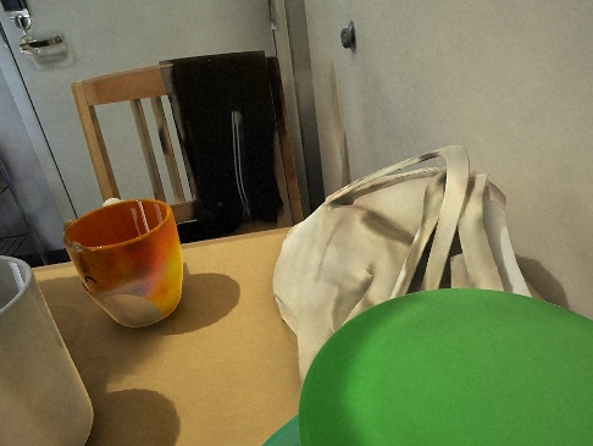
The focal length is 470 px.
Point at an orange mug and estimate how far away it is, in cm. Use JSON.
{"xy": [123, 236], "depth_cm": 43.7}
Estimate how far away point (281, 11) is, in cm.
168.0
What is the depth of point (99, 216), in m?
0.419
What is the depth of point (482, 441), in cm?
7.6
